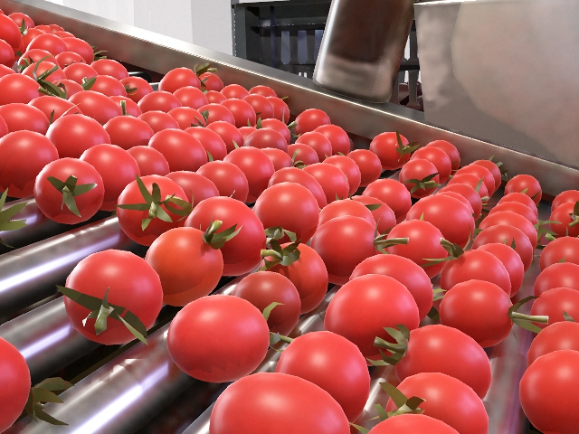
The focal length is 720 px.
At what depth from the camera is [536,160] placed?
51.2 cm

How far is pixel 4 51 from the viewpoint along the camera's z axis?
47.5 centimetres

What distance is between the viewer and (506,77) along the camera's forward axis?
0.530m

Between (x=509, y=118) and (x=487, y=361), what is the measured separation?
35.3 cm

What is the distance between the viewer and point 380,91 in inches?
22.25

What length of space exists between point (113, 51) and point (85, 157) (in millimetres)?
347

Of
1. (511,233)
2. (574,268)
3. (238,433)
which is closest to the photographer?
(238,433)

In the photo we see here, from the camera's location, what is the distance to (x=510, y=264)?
0.991ft

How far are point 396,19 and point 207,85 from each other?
152 millimetres

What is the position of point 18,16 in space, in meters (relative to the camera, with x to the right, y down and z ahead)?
(-0.232, -0.172, 0.620)

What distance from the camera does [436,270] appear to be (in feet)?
0.993

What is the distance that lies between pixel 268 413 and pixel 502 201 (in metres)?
0.310

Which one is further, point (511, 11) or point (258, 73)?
point (258, 73)

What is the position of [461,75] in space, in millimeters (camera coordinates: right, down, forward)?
(128, -105, 539)

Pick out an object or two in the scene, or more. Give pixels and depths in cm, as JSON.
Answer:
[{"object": "cherry tomato", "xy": [204, 338], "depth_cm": 19.2}]

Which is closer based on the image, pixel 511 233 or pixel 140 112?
pixel 511 233

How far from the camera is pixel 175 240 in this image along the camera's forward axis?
23.4 centimetres

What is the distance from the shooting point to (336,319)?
0.225 meters
